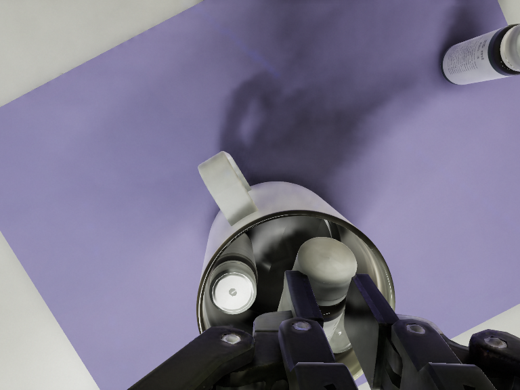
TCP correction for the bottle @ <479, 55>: 9 cm right, 9 cm up
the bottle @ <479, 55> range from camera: 24 cm
